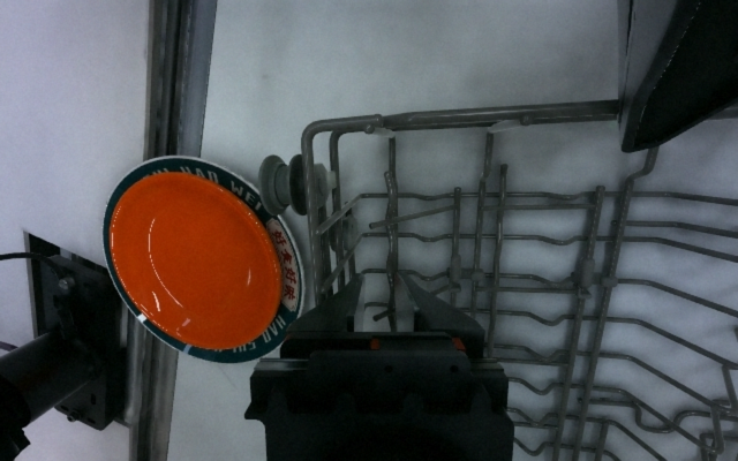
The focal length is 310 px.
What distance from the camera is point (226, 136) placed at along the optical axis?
0.235 metres

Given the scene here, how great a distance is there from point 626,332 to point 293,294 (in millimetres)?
245

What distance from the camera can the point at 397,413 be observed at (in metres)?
0.091

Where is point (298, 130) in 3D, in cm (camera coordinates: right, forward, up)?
(-5.1, 22.2, 7.2)

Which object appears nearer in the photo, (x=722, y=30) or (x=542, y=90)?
(x=722, y=30)

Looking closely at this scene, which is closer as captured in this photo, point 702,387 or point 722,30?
point 722,30

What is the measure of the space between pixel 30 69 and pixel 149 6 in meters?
0.125

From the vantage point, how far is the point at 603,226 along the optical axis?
0.200m

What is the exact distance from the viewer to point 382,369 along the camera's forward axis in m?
0.095

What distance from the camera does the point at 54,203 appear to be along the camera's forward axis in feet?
0.916

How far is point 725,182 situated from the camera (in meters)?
0.180

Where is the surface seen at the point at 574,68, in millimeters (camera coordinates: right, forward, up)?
(119, 179, 94)

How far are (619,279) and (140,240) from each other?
14.38 inches

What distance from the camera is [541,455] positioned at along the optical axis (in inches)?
10.31

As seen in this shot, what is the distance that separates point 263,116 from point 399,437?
0.214m

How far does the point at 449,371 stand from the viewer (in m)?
0.095

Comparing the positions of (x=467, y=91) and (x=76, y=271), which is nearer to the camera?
(x=467, y=91)
